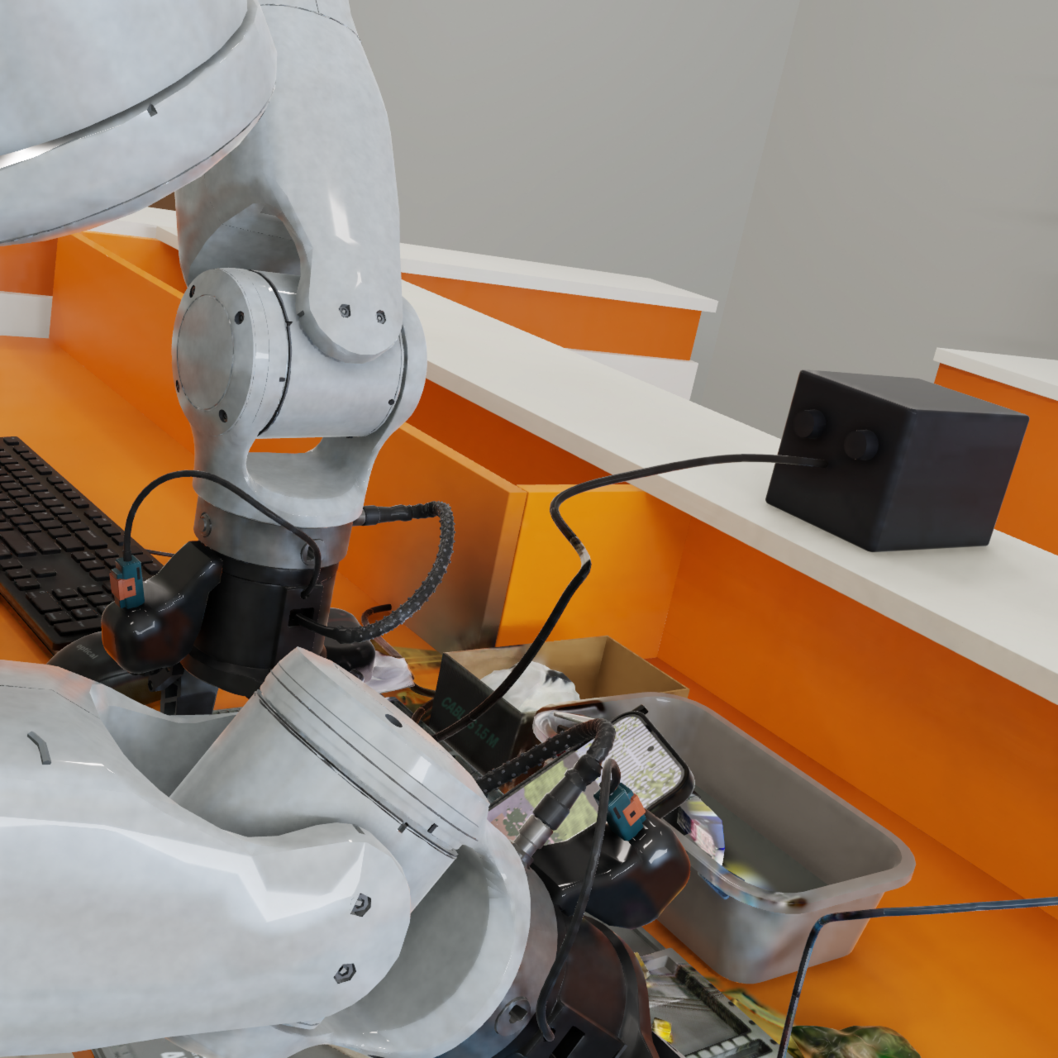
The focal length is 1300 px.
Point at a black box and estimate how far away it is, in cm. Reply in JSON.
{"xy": [904, 478], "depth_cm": 91.9}
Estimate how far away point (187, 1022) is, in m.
0.320
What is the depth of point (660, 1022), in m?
0.644
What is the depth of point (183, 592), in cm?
60.3
